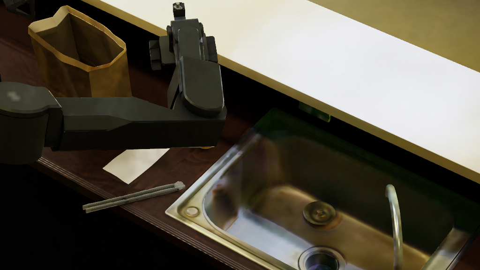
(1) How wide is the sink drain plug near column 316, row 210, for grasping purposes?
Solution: I'd say 0.08 meters.
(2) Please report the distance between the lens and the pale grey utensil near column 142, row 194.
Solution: Depth: 2.79 meters.
